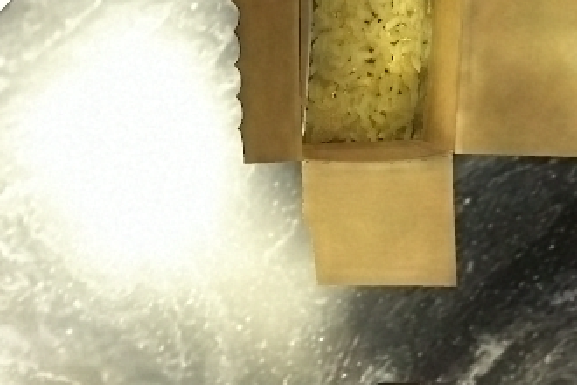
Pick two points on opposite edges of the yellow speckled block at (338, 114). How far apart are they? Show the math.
Physical size ≈ 1.8 cm
Edges: (315, 113), (366, 116)
Size in pixels = √((366 - 315)² + (116 - 113)²) = 51 px
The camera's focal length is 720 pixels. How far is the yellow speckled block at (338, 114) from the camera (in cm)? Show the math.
Distance from the camera = focal length × physical size / size in pixels = 720 × 1.8 / 51 = 25.4 cm
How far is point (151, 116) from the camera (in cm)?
31.9
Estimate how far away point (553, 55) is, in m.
0.182
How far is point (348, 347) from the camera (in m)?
0.347
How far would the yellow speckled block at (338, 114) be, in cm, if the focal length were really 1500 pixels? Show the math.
Distance from the camera = focal length × physical size / size in pixels = 1500 × 1.8 / 51 = 52.9 cm
